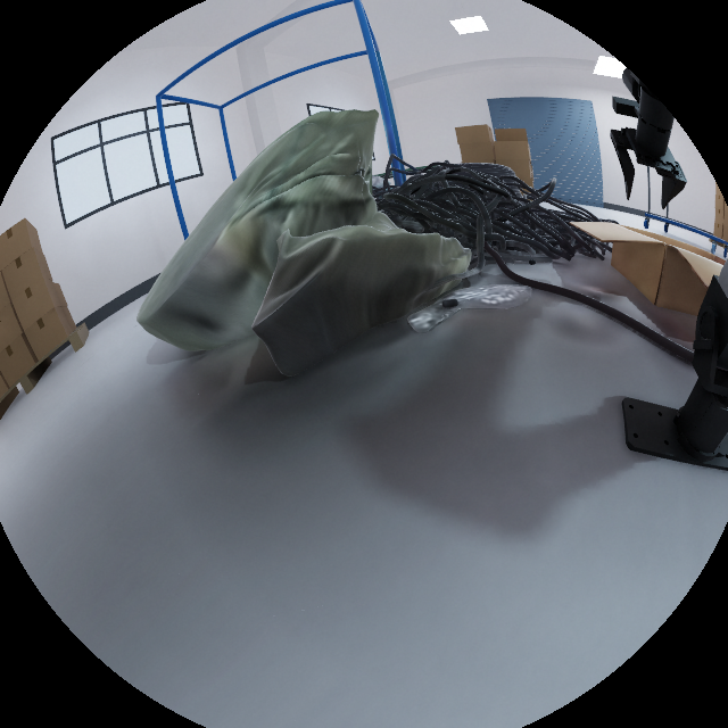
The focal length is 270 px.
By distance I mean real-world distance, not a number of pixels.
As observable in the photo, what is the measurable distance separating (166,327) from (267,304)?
269mm

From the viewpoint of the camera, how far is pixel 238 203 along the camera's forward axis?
387 millimetres

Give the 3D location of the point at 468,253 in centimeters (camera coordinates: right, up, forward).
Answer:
(20.4, 21.8, 48.0)

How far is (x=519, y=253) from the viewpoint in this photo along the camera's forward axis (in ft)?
2.110

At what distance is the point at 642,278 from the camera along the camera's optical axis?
36.3cm

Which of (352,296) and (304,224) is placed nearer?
(352,296)

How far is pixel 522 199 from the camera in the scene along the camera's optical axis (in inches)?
28.54

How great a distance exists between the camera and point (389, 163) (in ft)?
3.081

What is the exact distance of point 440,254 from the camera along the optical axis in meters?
0.413

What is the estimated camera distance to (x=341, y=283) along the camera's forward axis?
1.063ft

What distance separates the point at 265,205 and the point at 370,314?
241 millimetres

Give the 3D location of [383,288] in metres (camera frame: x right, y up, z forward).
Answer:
(0.028, 0.105, 0.370)

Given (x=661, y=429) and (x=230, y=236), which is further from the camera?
(x=230, y=236)

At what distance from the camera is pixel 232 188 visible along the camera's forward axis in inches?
15.98

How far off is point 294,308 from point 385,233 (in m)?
0.162

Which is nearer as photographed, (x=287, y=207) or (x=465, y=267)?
(x=287, y=207)

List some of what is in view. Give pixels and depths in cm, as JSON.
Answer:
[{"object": "clear plastic wrap", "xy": [474, 296], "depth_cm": 44.7}, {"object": "long black rubber cord", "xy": [607, 308], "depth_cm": 32.1}, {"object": "blue metal rack", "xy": [380, 90], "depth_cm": 88.2}, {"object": "open cardboard box", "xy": [663, 288], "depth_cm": 29.1}, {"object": "crumpled green sheet", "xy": [295, 292], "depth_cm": 29.1}]

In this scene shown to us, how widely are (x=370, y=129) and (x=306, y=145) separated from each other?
0.143m
